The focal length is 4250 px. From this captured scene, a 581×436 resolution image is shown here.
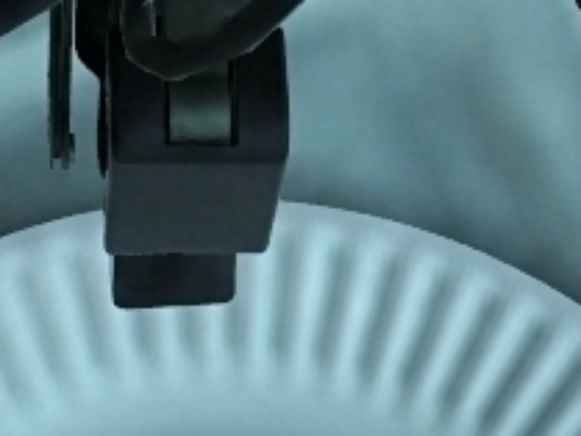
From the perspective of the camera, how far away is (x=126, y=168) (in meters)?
0.64

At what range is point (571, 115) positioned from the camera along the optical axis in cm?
80.2

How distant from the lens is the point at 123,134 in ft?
2.08

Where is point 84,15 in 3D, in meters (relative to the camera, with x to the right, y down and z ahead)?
(-0.033, -0.032, 0.678)

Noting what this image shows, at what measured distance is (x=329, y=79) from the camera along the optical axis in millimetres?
807

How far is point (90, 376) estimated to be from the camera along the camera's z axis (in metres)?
0.78

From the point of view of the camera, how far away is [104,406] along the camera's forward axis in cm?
78.3

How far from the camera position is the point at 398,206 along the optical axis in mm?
800

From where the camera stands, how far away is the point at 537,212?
2.621 feet

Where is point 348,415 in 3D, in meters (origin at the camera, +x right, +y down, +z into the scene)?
(0.011, 0.036, 0.785)

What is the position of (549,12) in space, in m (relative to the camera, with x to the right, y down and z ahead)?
(0.049, -0.039, 0.808)

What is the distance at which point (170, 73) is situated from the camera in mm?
516
